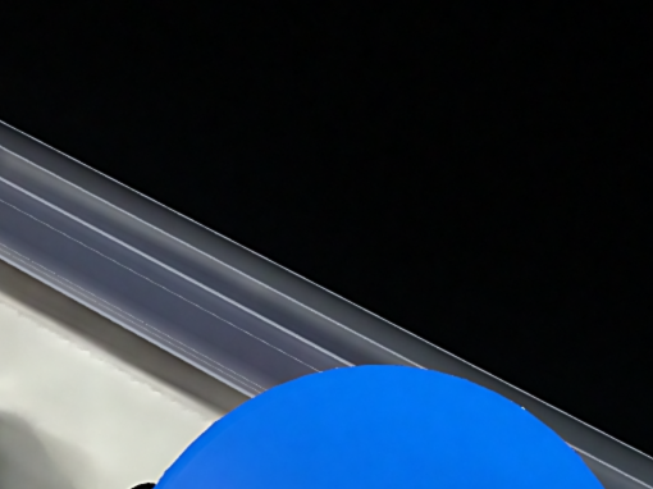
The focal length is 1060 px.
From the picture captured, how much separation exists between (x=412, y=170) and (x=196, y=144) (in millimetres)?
101

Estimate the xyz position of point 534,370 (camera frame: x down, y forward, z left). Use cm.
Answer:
(5.2, 44.2, -8.6)

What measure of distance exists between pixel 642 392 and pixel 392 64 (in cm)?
19.5

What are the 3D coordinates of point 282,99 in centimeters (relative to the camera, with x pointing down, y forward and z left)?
(-7.0, 50.8, 2.1)

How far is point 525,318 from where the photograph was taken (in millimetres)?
453

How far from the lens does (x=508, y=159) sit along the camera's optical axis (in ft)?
1.612

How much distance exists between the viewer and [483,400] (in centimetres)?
8.6

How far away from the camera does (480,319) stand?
0.453 metres

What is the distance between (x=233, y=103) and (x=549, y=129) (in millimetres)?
151

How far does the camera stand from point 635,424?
431mm

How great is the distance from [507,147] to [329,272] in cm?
10.5

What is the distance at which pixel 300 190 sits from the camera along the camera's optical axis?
1.589 ft

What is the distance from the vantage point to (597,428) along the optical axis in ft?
1.413

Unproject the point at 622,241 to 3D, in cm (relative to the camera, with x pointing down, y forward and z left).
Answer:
(-0.1, 47.0, -13.2)

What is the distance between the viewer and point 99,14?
534 mm

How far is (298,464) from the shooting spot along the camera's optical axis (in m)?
0.085
